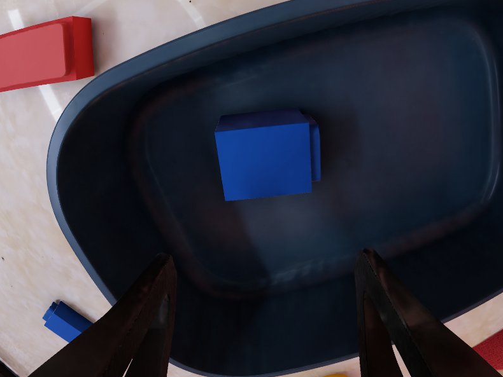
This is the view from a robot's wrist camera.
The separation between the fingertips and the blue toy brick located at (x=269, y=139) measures 5.1 cm.
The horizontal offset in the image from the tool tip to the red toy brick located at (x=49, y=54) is 10.3 cm to the left.
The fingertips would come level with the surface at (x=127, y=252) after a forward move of 2.3 cm.
